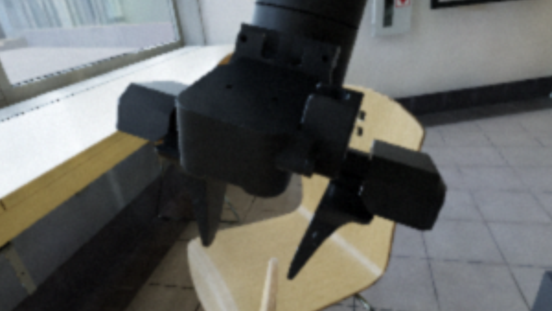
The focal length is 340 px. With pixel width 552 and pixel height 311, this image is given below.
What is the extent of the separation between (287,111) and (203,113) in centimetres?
3.1

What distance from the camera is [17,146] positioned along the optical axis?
1.016 metres

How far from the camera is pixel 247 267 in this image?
0.849 metres

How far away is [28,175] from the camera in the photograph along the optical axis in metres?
0.810

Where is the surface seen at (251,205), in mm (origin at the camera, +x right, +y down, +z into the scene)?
(-142, 295, 1970)

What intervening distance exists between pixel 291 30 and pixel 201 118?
0.225 feet

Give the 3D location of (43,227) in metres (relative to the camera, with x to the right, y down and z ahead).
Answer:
(-0.870, 0.274, 1.275)

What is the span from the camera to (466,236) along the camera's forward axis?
154.7cm

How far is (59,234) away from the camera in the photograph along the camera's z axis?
1.344 m

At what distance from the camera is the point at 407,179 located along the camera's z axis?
0.164 m

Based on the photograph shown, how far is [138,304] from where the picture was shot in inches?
53.65

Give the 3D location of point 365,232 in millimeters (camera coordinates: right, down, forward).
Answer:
(228, 200, 859)

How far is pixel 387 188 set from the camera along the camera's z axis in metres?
0.164

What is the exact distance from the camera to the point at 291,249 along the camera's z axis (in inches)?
36.43
